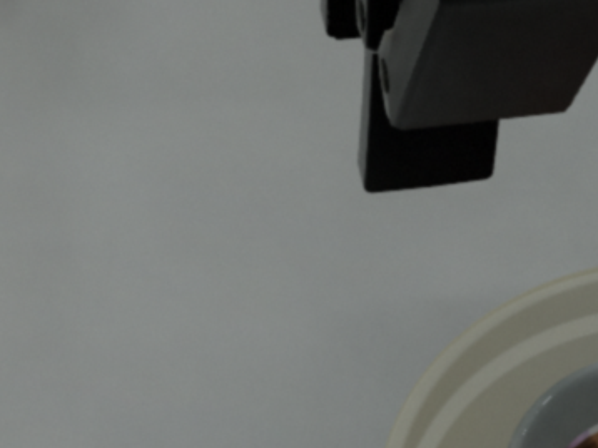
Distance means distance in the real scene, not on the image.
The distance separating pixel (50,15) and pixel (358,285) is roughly 10cm.
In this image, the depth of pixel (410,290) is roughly 61cm.
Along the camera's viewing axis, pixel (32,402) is 59cm out.
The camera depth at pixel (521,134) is 64cm.
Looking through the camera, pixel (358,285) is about 61cm away.
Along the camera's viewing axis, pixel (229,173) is 62cm out.
